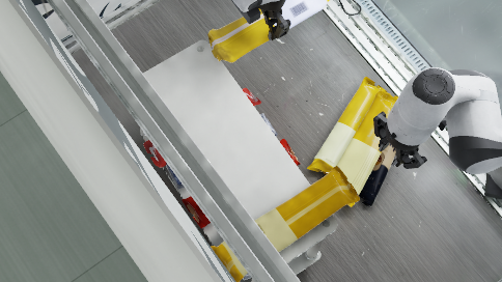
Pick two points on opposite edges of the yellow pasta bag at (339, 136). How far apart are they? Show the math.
Real span ≈ 27.4 cm
Edge pixels: (316, 171), (375, 85)
Span in pixels = √((375 − 316)² + (171 − 85)²) = 104 px
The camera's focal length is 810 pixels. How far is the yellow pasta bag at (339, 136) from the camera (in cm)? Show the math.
Depth = focal length × real span ÷ span in pixels = 810 × 27.4 ÷ 104 = 213.4 cm
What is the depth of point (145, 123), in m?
0.785
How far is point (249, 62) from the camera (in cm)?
211.1
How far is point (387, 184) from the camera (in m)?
2.006
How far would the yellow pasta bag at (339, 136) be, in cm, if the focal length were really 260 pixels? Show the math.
Depth = focal length × real span ÷ span in pixels = 260 × 27.4 ÷ 104 = 68.5 cm
